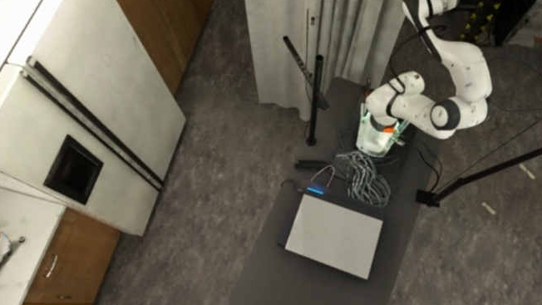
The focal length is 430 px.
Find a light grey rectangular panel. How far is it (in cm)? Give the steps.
Position in the image: (328, 227)
Endpoints: (295, 218), (375, 247)
Size in the image = sqrt((375 - 295)^2 + (247 - 218)^2) = 85 px
Actual size ≈ 34.0 cm
Depth = focal length * actual size / size in the image = 430 * 34.0 / 85 = 172.0 cm
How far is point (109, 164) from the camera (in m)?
2.137
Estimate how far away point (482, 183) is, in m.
2.901
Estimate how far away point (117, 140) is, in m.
2.131
